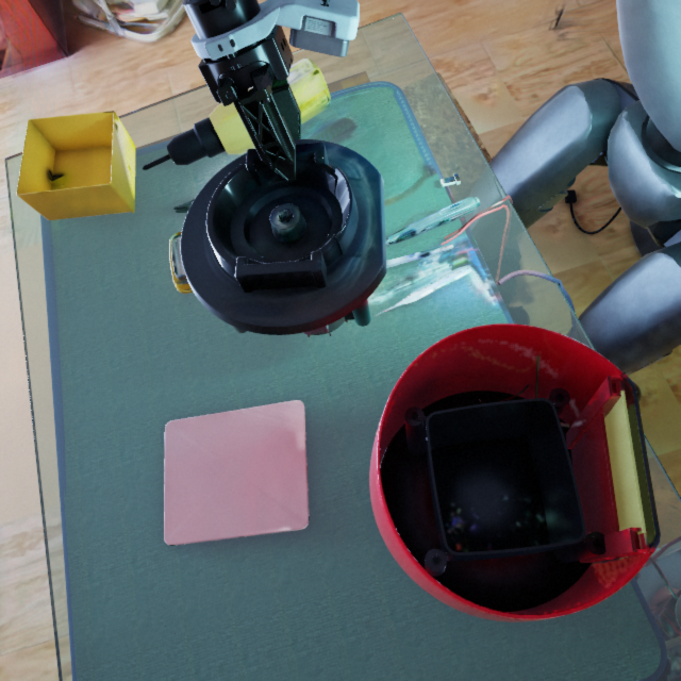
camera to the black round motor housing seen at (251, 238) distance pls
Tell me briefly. Somewhere near 466mm.
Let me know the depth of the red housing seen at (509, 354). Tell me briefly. About 451mm.
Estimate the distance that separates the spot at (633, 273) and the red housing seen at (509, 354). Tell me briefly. Somewhere around 268mm.
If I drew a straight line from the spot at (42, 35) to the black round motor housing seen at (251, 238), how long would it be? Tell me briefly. About 1795mm.
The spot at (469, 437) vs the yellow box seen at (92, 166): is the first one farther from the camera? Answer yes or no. no
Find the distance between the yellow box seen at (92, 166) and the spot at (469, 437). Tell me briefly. Just about 584mm.
